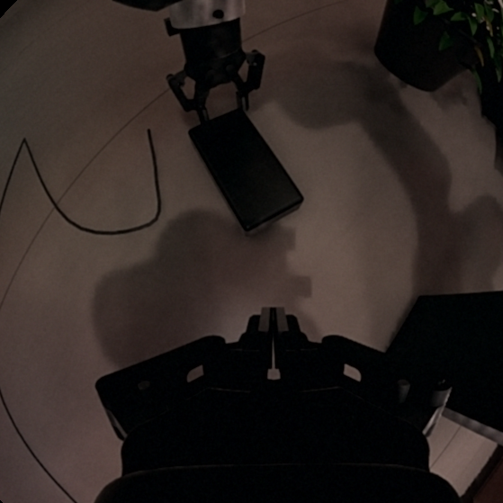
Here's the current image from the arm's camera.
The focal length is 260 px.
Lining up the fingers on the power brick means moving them 4.6 cm to the left and 13.9 cm up.
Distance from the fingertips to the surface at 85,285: 32.6 cm.
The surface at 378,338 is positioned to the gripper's right.
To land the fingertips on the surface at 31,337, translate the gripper 41.8 cm to the left, 11.3 cm down and 11.8 cm forward.
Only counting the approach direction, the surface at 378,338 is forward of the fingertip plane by 17.8 cm.
